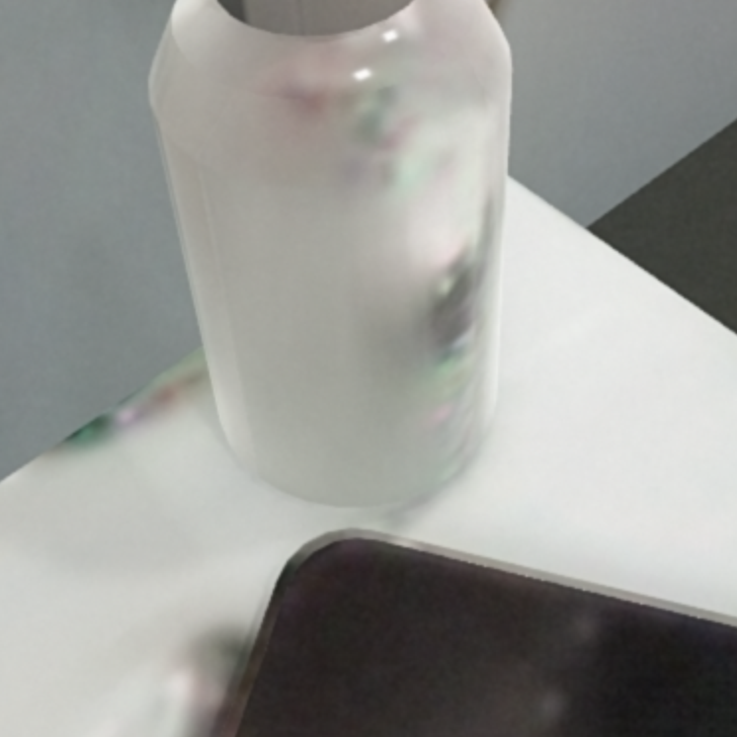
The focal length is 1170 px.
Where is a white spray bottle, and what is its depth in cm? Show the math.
Position in the image: (354, 360)
Edges: (182, 245), (505, 216)
Span in pixels = √((505 - 182)² + (245 - 216)²) = 324 px
Physical span ≈ 3.8 cm
Depth = focal length × physical span / span in pixels = 1170 × 3.8 / 324 = 13.7 cm
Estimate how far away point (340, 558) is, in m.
0.146
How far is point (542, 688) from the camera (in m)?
0.132
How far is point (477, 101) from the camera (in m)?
0.121
